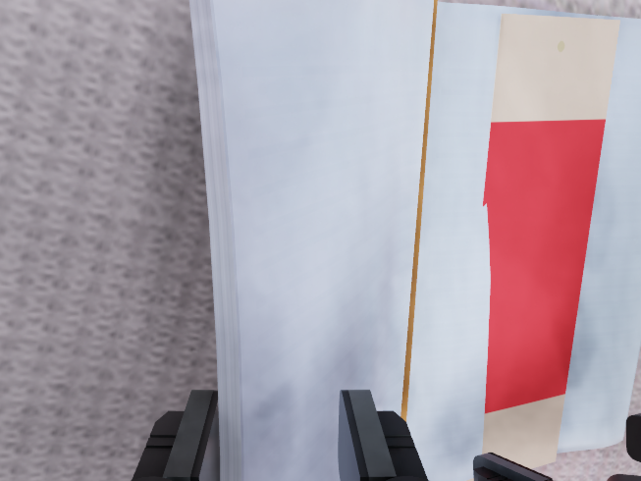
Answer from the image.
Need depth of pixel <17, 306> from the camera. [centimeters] Around 21.1 cm
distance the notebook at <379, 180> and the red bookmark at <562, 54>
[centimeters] Around 12.5 cm
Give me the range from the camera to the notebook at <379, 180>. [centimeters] Around 20.8 cm
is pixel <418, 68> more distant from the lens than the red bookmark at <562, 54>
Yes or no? No
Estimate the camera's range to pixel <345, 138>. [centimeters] Around 17.7 cm
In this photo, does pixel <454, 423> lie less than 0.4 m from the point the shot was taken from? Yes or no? Yes
